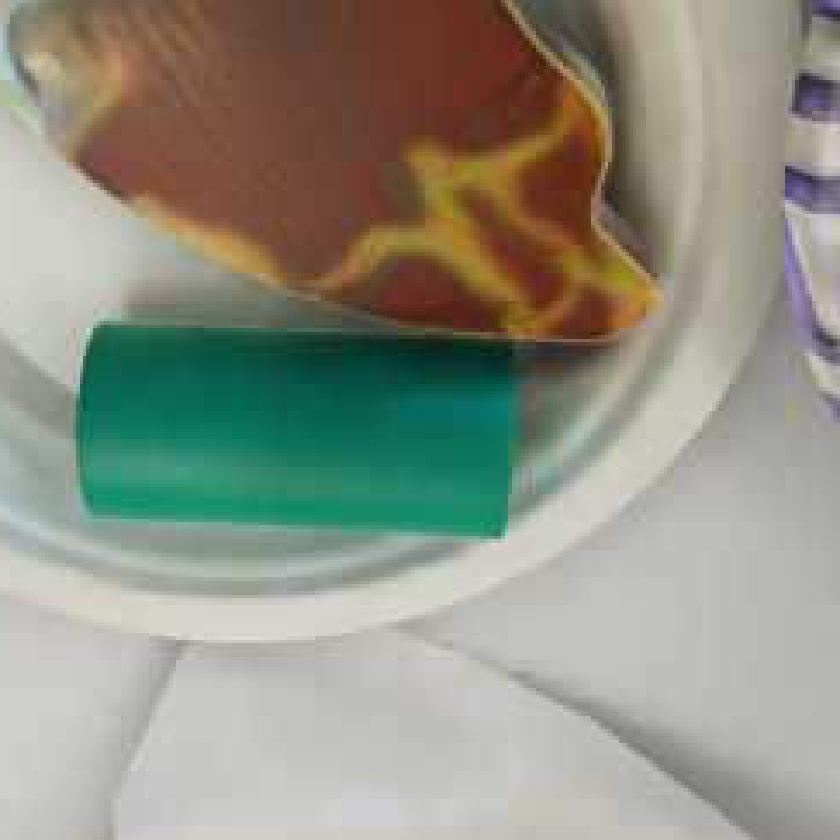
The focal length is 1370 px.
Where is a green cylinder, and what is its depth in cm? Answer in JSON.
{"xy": [392, 399], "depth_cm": 18.5}
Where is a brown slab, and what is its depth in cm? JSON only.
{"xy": [361, 112], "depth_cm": 17.3}
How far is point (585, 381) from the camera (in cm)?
20.3
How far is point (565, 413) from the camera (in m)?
0.205
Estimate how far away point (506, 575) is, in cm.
21.6
